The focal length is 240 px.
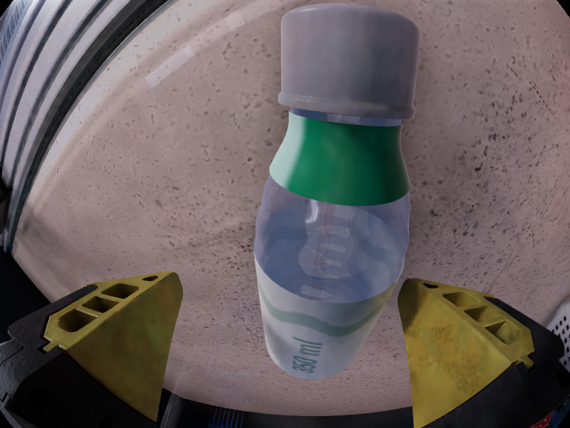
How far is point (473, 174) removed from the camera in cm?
9.1

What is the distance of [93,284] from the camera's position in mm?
64

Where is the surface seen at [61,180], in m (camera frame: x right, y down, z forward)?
(-0.176, -0.027, 0.128)

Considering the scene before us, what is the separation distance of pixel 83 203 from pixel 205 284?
0.383 feet

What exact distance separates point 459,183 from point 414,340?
77 millimetres

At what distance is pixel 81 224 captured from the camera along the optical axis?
0.499 feet

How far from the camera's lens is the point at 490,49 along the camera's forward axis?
0.057m

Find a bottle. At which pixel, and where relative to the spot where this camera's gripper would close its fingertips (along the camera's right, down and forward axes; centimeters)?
(323, 279), offset (0.8, -1.3, -2.9)

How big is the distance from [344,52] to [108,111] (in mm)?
124

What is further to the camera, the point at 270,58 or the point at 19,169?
the point at 19,169

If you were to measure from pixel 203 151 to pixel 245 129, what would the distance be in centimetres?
2.4

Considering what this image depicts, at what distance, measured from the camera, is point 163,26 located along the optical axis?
0.236 ft

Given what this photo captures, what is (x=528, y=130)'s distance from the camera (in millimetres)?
71

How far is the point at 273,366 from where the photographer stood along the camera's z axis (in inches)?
9.58

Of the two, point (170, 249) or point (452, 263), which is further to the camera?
point (170, 249)

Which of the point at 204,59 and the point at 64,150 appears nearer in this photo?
the point at 204,59

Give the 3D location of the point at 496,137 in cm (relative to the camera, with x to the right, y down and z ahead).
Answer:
(10.2, -3.7, 7.8)

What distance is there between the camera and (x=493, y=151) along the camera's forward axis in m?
0.082
